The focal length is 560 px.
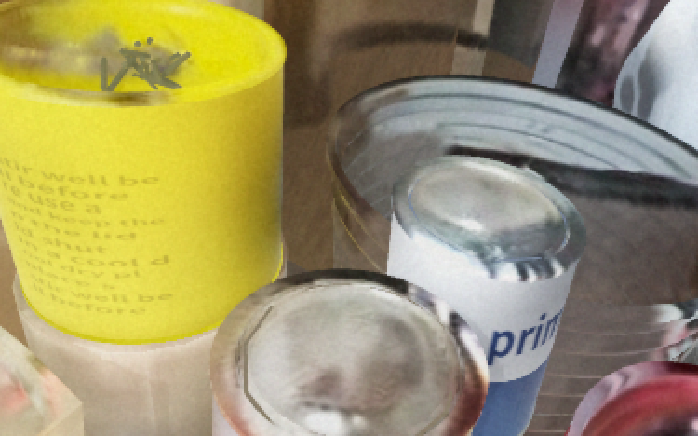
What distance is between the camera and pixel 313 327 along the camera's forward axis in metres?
0.238

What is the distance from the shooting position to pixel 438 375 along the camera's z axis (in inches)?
8.74

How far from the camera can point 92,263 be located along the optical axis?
0.957 ft

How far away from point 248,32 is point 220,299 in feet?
0.511

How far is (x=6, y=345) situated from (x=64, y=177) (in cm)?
9.1

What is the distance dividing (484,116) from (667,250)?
0.697 ft

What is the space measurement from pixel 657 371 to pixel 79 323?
28.0 centimetres

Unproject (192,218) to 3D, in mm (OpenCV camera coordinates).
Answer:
(-75, -1, 286)

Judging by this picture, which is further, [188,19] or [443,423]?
[188,19]

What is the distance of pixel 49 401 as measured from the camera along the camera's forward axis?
0.281 meters

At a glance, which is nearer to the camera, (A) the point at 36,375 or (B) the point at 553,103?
(A) the point at 36,375

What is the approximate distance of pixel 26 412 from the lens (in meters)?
0.291

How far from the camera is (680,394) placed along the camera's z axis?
193 mm

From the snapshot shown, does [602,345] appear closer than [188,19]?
Yes

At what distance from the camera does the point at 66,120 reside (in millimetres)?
243

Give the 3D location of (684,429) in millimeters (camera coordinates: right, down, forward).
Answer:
(122, 77, 197)

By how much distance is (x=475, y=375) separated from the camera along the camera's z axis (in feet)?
0.711
